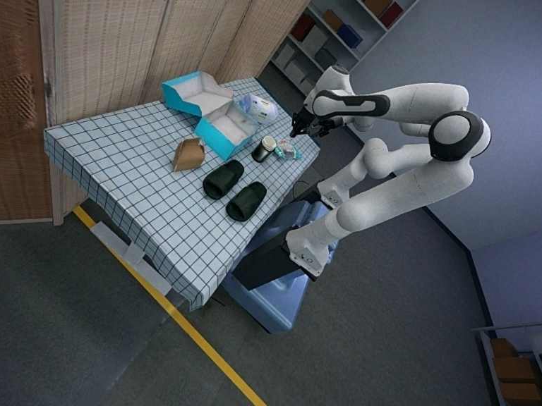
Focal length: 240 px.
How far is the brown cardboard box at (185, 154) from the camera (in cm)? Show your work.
True span ≈ 11.6 cm
Endpoints: (174, 156), (204, 152)
Apparent span = √((204 - 174)² + (156 - 152)²) = 30 px
Distance from the camera = focal length × true span / apparent span = 240 × 11.6 / 30 = 92.8 cm
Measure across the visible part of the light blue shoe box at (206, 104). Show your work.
True span ≈ 42.9 cm
Endpoints: (178, 77), (246, 143)
Apparent span = √((246 - 178)² + (143 - 77)²) = 95 px
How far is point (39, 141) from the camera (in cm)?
81.3
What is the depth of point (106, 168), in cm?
77.3
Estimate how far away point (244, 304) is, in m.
1.431
